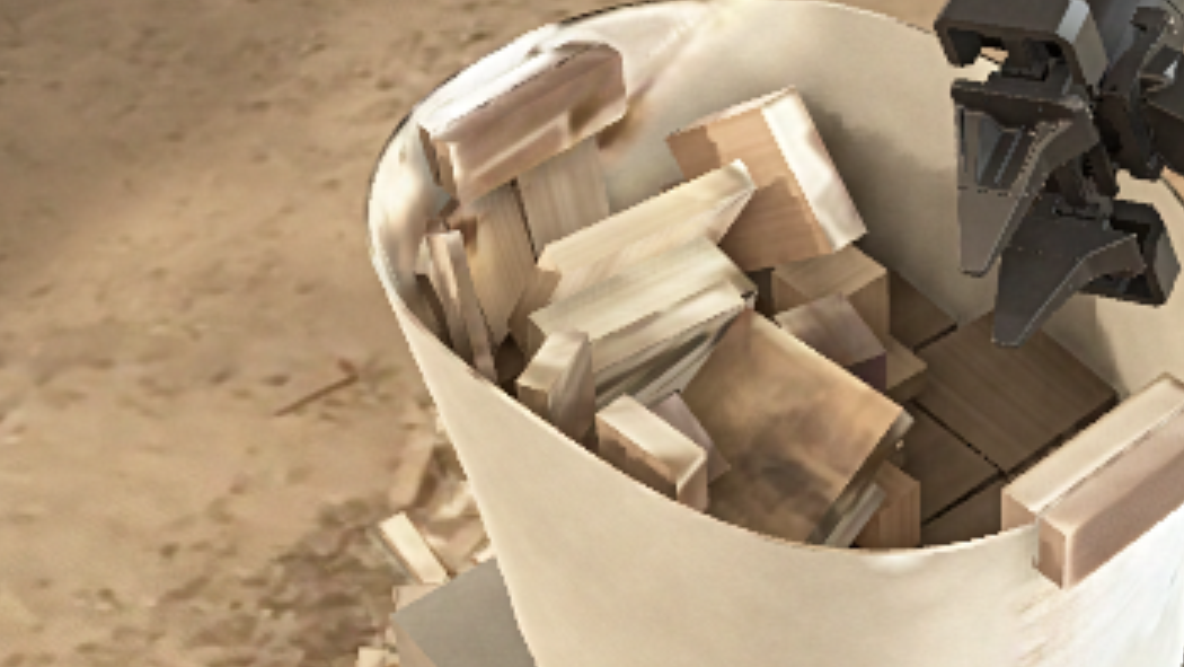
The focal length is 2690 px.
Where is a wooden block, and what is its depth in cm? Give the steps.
Pixel: (603, 259)
Edges: (514, 307), (751, 182)
Span in the image = √((751 - 514)² + (307 - 182)²) = 268 px
True span ≈ 14.0 cm
Depth = focal length · true span / span in the image = 2690 · 14.0 / 268 = 140.5 cm
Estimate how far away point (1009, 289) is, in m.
1.135
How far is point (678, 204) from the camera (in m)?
1.342
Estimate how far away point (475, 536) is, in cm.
278.2
